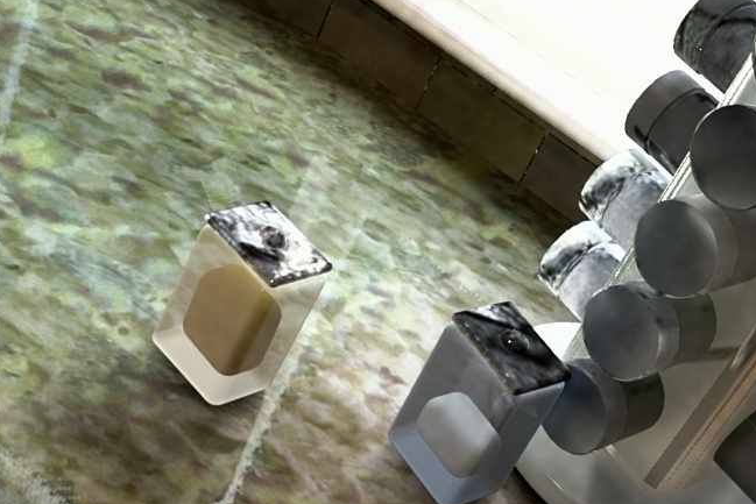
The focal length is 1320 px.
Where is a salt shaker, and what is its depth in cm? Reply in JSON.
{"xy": [453, 398], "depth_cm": 66.8}
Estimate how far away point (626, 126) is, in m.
0.73
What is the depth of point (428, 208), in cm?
90.3
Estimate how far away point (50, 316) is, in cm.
68.5
